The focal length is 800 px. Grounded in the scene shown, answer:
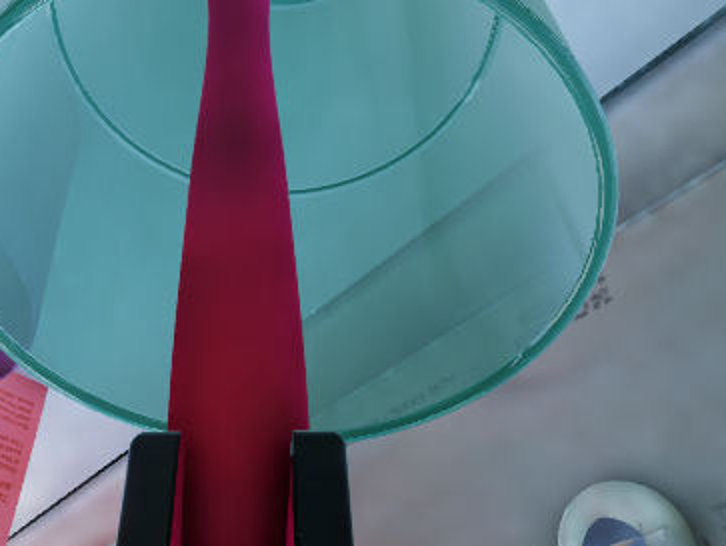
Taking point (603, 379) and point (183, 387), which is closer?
point (183, 387)

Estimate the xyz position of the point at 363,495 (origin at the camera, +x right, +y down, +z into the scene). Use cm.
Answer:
(-0.1, 8.3, 30.5)

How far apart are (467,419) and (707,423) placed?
77 mm

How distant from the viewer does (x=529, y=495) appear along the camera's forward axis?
0.868 ft

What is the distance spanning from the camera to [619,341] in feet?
0.847

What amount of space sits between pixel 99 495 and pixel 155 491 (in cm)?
32.2

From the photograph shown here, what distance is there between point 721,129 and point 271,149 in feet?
0.579

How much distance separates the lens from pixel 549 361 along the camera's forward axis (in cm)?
27.1

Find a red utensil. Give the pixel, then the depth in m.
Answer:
(243, 469), 0.107 m

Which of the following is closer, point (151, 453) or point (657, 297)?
point (151, 453)

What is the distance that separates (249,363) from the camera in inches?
4.47

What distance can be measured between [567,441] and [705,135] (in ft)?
0.338

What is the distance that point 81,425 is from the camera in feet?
1.137

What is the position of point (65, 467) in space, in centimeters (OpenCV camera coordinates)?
(-14.2, 9.2, 36.9)

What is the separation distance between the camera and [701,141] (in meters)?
0.258

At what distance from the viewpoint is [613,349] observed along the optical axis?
0.849 ft

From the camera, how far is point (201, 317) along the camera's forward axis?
0.377 ft
